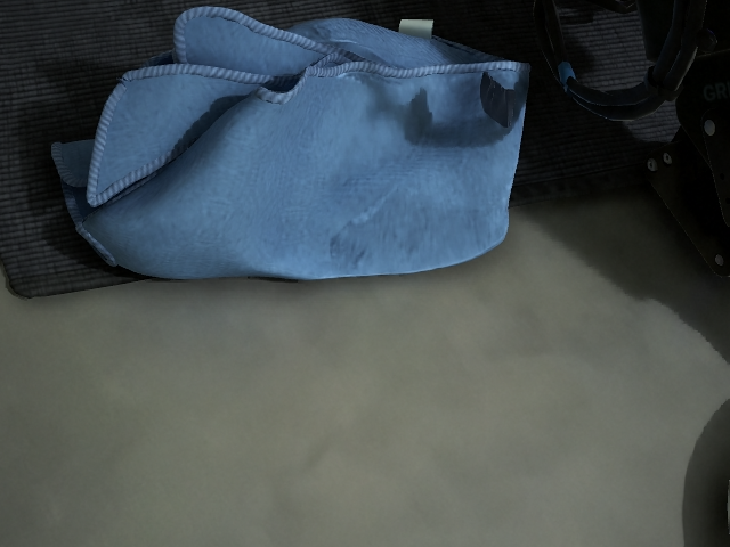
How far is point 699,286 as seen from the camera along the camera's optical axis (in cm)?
38.7

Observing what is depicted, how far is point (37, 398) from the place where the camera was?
0.332 m

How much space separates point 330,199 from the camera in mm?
360

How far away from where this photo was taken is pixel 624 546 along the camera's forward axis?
1.087 ft

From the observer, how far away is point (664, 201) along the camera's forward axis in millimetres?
394

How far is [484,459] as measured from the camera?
34.0cm

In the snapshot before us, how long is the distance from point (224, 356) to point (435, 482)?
0.279 feet

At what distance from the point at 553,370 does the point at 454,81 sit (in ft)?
0.374

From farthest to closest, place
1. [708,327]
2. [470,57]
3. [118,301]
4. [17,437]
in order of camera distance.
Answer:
1. [470,57]
2. [708,327]
3. [118,301]
4. [17,437]

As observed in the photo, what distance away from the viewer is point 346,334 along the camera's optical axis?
0.358 metres

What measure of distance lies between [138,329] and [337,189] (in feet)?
0.285

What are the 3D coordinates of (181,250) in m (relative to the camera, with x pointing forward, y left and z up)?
(0.332, 0.061, 0.008)

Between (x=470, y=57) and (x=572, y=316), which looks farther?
(x=470, y=57)

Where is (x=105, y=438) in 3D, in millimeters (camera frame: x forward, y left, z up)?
(328, 86, -54)

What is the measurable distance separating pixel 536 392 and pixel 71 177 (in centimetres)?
18.4

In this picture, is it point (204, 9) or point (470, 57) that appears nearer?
point (204, 9)

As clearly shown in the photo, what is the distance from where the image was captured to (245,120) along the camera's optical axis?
0.321m
